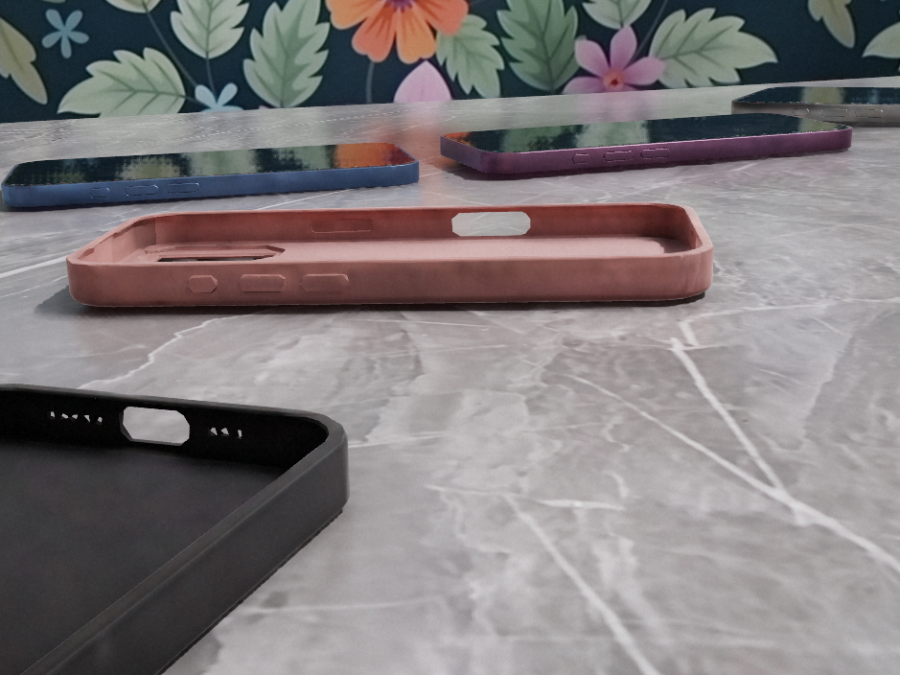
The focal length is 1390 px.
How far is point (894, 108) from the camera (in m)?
0.582
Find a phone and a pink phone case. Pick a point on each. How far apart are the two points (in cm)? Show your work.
Phone: at (765, 127), depth ≈ 53.6 cm
Pink phone case: at (681, 266), depth ≈ 30.3 cm
Offset in the image plane ≈ 12.6 cm
Depth offset = 53.6 - 30.3 = 23.3 cm
Straight-line distance = √(offset in the image plane² + depth offset²) = √(12.6² + 23.3²) = 26.5 cm
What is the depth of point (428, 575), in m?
0.175
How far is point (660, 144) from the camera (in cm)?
50.4
